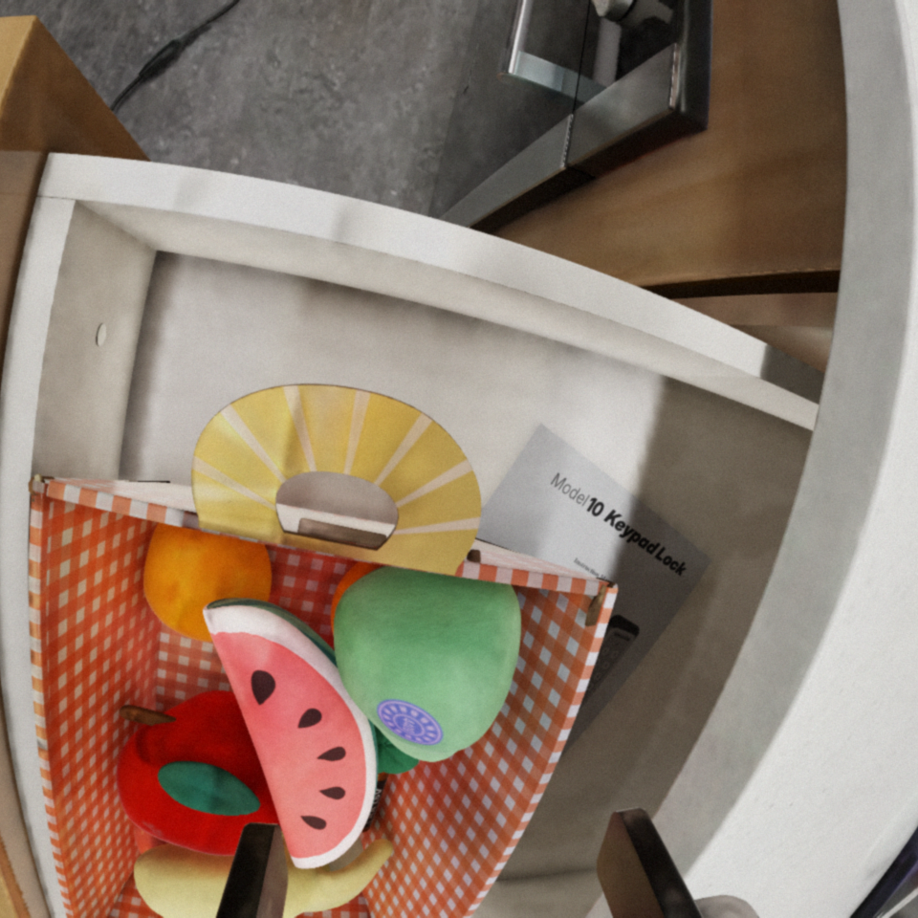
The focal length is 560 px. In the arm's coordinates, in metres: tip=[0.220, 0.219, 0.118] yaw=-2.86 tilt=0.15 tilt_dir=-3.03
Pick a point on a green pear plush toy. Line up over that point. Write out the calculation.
Green pear plush toy: at (420, 633)
Spot straight below the gripper: (400, 690)
Error right in the picture ≈ 0.007 m
Error up in the picture ≈ 0.014 m
Picture right, in the arm's axes = (cos(yaw), sin(yaw)) = (cos(-2.86), sin(-2.86)) = (-0.961, -0.278)
Picture up, in the arm's axes = (-sin(yaw), cos(yaw)) = (0.278, -0.961)
Move = error right × picture right + error up × picture up = 0.007 × (-0.961, -0.278) + 0.014 × (0.278, -0.961) = (-0.003, -0.015) m
New position = tip + move = (0.220, 0.219) + (-0.003, -0.015) = (0.217, 0.204) m
Distance to move = √((-0.003)² + (-0.015)²) = 0.015 m
Lined up before the move (within 0.02 m)? 0.015 < 0.02, so yes
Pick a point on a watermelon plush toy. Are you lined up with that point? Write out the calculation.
Watermelon plush toy: at (286, 732)
Spot straight below the gripper: (400, 690)
Error right in the picture ≈ -0.037 m
Error up in the picture ≈ -0.036 m
Picture right, in the arm's axes = (cos(yaw), sin(yaw)) = (cos(-2.86), sin(-2.86)) = (-0.961, -0.278)
Picture up, in the arm's axes = (-sin(yaw), cos(yaw)) = (0.278, -0.961)
Move = error right × picture right + error up × picture up = -0.037 × (-0.961, -0.278) + (-0.036) × (0.278, -0.961) = (0.026, 0.045) m
New position = tip + move = (0.220, 0.219) + (0.026, 0.045) = (0.246, 0.264) m
Distance to move = √(0.026² + 0.045²) = 0.052 m
Lined up (within 0.02 m)? 0.052 ≥ 0.02, so no
